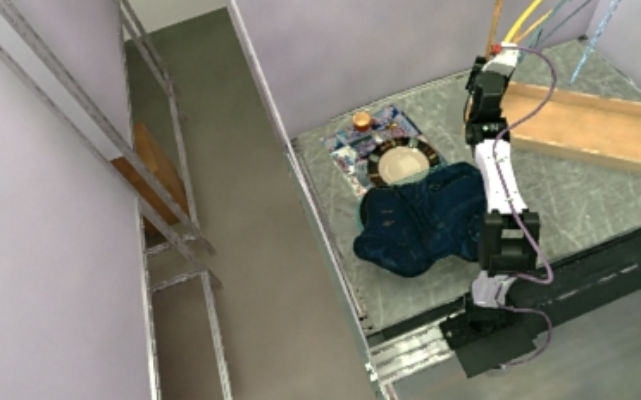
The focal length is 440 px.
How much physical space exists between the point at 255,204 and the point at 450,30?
1.51 meters

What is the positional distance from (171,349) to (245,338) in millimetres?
366

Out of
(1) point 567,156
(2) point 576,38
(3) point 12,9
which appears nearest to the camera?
(3) point 12,9

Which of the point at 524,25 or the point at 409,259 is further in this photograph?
the point at 524,25

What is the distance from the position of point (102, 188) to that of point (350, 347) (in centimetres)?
130.4

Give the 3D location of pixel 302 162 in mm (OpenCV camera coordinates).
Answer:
(-58, -132, 1484)

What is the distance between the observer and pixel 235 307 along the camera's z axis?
2257mm

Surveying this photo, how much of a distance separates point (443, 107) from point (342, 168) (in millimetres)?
425

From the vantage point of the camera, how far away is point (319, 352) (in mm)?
2091

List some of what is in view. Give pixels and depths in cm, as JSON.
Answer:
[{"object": "patterned placemat", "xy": [355, 176], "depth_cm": 142.2}, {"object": "dark blue denim garment", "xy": [404, 256], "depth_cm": 112.8}]

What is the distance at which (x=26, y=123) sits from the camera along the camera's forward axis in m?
1.01

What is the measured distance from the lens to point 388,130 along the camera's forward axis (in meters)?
1.50

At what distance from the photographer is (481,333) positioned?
1.12 metres

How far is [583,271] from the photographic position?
3.840 ft

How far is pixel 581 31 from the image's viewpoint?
1.57 meters

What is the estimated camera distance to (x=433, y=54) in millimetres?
1459

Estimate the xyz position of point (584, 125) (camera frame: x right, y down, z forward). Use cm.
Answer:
(84.7, -24.5, 138.5)

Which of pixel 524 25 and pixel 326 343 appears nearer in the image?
pixel 524 25
